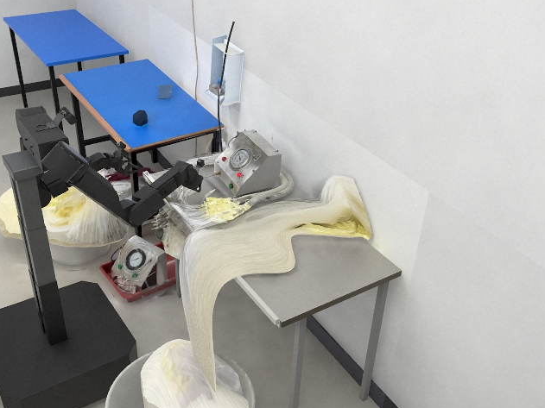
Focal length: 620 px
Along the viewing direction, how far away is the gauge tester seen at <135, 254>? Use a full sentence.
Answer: In camera coordinates, the gauge tester seen at <135, 254> has a depth of 3.55 metres.
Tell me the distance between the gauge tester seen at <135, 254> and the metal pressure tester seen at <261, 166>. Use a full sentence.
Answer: Going straight from the gauge tester seen at <135, 254> to the metal pressure tester seen at <261, 166> covers 1.09 metres.
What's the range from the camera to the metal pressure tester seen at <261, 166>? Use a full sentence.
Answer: In this image, the depth of the metal pressure tester seen at <261, 166> is roughly 2.88 metres.
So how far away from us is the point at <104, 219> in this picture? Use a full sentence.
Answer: In camera coordinates, the point at <104, 219> has a depth of 3.51 metres.
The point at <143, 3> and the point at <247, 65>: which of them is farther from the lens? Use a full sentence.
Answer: In this photo, of the point at <143, 3> and the point at <247, 65>, the more distant one is the point at <143, 3>.
